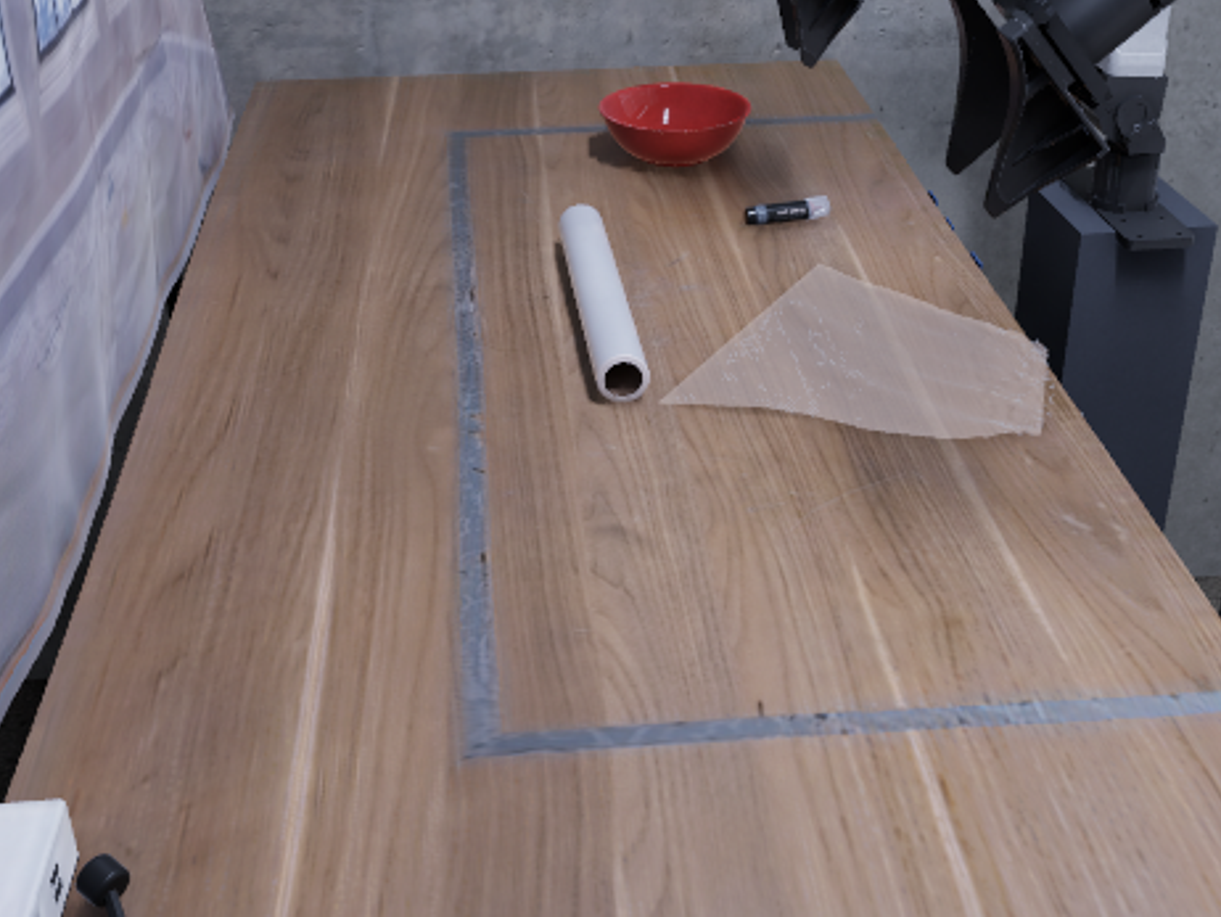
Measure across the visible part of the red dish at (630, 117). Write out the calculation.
Physical span ≈ 13.9 cm
Opposite edges: (608, 124), (741, 124)
Span in the image = 741 − 608 = 133 px
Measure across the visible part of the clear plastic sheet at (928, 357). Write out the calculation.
Physical span ≈ 25.4 cm
Opposite edges: (737, 333), (1045, 373)
Span in the image = √((1045 − 737)² + (373 − 333)²) = 311 px
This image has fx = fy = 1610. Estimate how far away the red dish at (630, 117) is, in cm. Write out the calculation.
Depth = focal length × physical span ÷ span in the image = 1610 × 13.9 ÷ 133 = 168.3 cm
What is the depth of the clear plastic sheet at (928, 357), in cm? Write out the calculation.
Depth = focal length × physical span ÷ span in the image = 1610 × 25.4 ÷ 311 = 131.5 cm
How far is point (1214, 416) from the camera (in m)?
2.380
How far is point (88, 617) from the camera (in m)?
1.002
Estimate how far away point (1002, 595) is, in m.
1.022
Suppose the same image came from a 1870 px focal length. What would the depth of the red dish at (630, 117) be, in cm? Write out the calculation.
Depth = focal length × physical span ÷ span in the image = 1870 × 13.9 ÷ 133 = 195.4 cm
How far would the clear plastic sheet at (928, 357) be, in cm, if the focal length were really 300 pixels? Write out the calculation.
Depth = focal length × physical span ÷ span in the image = 300 × 25.4 ÷ 311 = 24.5 cm
